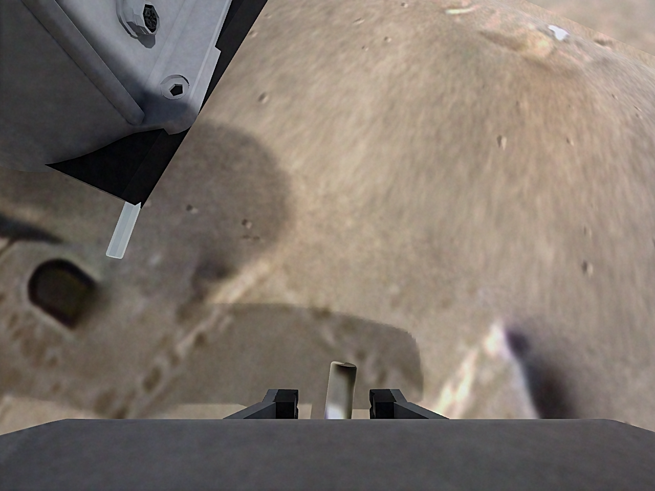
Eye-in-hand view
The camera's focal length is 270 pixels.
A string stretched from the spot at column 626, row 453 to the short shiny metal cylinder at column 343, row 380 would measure 9.7 centimeters.
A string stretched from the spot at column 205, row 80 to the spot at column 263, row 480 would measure 19.7 centimeters.
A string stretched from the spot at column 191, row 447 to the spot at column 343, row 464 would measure 4.2 centimeters.
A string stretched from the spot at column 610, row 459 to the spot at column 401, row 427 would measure 5.2 centimeters.
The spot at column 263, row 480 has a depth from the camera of 6.3 centimeters.
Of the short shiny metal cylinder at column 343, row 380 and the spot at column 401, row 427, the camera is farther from the short shiny metal cylinder at column 343, row 380.
